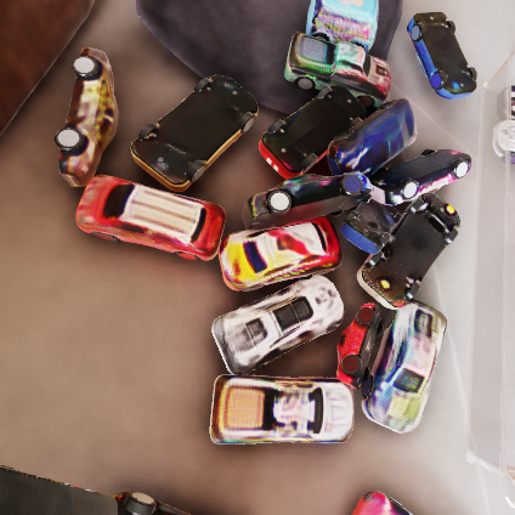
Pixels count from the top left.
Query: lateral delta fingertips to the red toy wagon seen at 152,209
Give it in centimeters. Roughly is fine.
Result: I'd say 8 centimeters to the left.
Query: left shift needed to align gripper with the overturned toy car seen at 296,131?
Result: yes
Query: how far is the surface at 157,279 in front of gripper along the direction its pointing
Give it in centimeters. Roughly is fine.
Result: Approximately 12 centimeters.
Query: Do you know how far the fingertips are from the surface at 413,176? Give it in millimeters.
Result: 178 millimeters from the fingertips.
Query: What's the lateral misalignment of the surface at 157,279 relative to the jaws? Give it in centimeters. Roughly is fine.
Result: I'd say 8 centimeters to the left.
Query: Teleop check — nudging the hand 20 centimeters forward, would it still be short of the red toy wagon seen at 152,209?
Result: no
